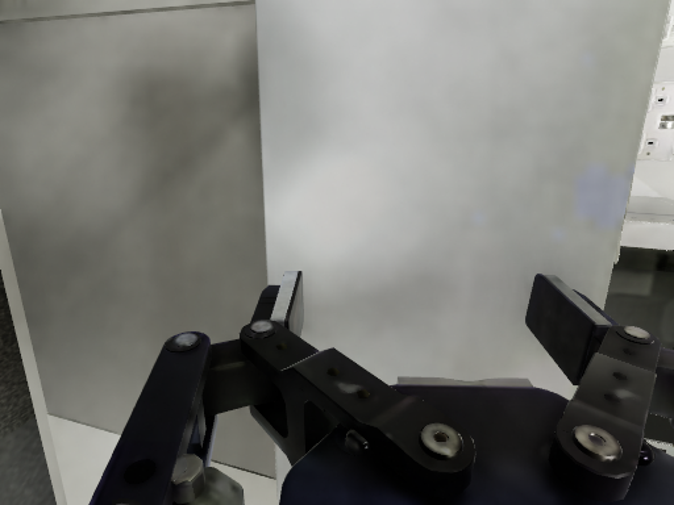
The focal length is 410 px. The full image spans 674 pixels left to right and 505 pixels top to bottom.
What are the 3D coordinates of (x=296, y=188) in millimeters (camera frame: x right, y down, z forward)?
(-20, -32, 210)

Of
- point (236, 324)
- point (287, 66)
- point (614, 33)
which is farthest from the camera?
point (236, 324)

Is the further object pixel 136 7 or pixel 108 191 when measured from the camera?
pixel 108 191

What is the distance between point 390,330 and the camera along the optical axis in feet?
0.71

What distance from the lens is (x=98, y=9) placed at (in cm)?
46.7

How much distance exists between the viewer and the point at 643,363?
0.323ft

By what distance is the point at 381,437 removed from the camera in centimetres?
7.0

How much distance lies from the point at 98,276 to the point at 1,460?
19.09 inches

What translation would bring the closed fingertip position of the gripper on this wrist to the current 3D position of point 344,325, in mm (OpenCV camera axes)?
(-26, 28, 55)

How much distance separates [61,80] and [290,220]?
1.565 feet

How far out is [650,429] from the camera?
2.191 feet

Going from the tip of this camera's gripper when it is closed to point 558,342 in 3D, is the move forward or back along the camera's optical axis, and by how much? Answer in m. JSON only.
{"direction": "back", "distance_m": 0.033}

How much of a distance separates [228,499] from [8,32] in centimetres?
67.3

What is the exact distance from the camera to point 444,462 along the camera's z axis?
0.06 metres

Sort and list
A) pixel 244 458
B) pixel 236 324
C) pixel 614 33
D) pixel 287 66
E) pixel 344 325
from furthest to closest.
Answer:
1. pixel 244 458
2. pixel 236 324
3. pixel 344 325
4. pixel 287 66
5. pixel 614 33

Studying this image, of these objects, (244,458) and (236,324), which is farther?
(244,458)

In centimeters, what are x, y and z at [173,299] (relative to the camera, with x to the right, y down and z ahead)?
(-22.0, 6.3, 55.6)

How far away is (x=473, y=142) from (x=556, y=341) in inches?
3.48

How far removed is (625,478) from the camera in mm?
63

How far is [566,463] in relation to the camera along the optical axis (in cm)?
6.6

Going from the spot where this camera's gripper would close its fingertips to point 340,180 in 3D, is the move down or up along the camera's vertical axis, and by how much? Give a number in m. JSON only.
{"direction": "up", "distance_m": 0.047}

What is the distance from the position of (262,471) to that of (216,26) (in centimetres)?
57.4

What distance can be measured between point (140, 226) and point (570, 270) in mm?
508

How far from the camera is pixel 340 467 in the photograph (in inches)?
2.79

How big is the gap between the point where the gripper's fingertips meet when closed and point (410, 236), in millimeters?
37

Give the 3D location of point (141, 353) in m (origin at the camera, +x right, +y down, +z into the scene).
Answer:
(-0.285, 0.147, 0.604)

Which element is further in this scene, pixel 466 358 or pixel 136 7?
pixel 136 7
